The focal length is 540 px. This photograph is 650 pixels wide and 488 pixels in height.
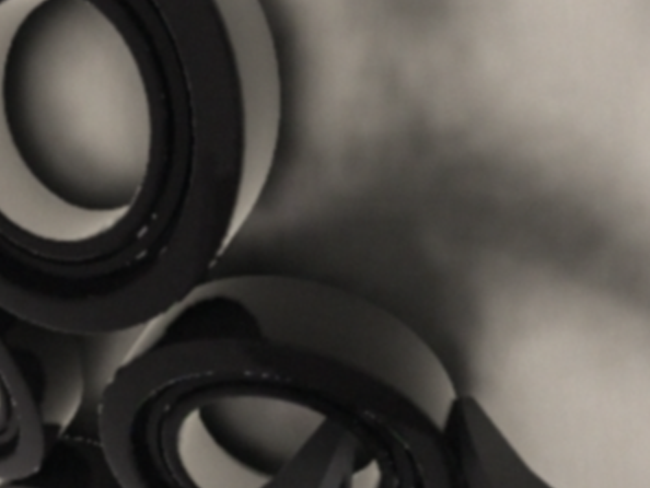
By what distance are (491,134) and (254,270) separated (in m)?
0.050

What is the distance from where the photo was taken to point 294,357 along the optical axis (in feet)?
0.263

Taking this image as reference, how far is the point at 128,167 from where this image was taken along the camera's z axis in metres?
0.096

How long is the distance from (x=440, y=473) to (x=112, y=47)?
0.311ft

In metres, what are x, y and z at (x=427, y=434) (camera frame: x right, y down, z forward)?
(0.016, 0.031, 0.083)

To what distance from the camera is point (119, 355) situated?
117mm

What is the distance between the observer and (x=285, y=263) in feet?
0.328

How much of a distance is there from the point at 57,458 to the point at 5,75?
0.312ft

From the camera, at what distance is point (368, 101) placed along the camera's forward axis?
0.085 metres

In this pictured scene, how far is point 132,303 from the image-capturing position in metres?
0.082

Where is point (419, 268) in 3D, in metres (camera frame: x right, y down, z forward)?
(0.017, 0.004, 0.096)

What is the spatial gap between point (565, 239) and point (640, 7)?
4.3 centimetres

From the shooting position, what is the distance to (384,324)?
0.093 meters

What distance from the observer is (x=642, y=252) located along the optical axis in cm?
8.8
